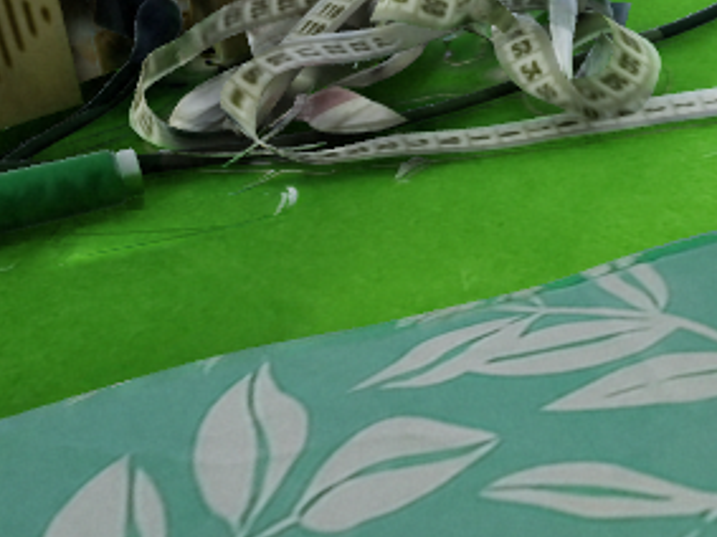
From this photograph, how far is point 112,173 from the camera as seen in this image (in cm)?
34.2

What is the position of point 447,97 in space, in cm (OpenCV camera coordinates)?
(3.2, -6.2, 39.0)

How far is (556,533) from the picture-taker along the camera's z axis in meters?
0.205

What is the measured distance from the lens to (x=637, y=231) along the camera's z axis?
0.297 m

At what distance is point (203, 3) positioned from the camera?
430 millimetres

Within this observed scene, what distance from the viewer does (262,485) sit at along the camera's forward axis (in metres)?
0.229

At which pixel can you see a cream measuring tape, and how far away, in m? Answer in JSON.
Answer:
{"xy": [282, 29], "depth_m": 0.402}

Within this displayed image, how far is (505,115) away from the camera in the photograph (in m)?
0.371

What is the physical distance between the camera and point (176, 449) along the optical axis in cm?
24.2

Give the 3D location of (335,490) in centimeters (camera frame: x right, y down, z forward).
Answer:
(-0.4, 4.5, 22.4)

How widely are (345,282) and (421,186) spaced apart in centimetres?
5.4

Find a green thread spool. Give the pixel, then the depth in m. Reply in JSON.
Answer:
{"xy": [3, 191], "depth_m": 0.335}

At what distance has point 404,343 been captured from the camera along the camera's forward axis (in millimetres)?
262

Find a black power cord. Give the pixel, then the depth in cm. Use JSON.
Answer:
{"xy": [153, 8], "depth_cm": 38.9}

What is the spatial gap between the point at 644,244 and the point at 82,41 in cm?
23.5
